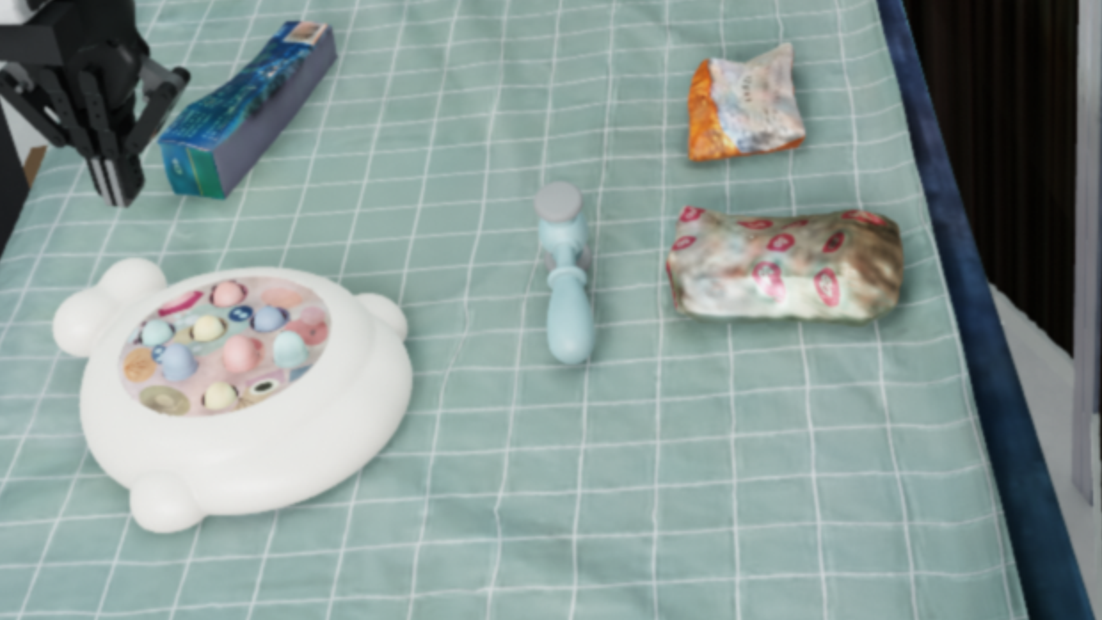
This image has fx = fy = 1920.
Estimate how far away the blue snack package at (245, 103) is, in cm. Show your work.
Real size ≈ 5.9 cm
Edge pixels: (224, 85), (280, 133)
Size in pixels = sqrt((280 - 224)^2 + (133 - 85)^2) = 74 px
Depth = focal length * real size / size in pixels = 1920 * 5.9 / 74 = 153.1 cm
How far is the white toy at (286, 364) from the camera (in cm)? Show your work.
Real size ≈ 21.5 cm
Edge pixels: (80, 411), (406, 337)
Size in pixels = sqrt((406 - 80)^2 + (411 - 337)^2) = 334 px
Depth = focal length * real size / size in pixels = 1920 * 21.5 / 334 = 123.6 cm
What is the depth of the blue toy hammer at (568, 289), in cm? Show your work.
Real size ≈ 13.0 cm
Edge pixels: (557, 181), (577, 364)
Size in pixels = sqrt((577 - 557)^2 + (364 - 181)^2) = 184 px
Depth = focal length * real size / size in pixels = 1920 * 13.0 / 184 = 135.7 cm
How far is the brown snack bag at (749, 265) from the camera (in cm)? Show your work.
Real size ≈ 15.6 cm
Edge pixels: (666, 264), (902, 269)
Size in pixels = sqrt((902 - 666)^2 + (269 - 264)^2) = 236 px
Depth = focal length * real size / size in pixels = 1920 * 15.6 / 236 = 126.9 cm
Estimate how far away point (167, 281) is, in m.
1.403
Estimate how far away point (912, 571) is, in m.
1.079
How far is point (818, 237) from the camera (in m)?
1.281
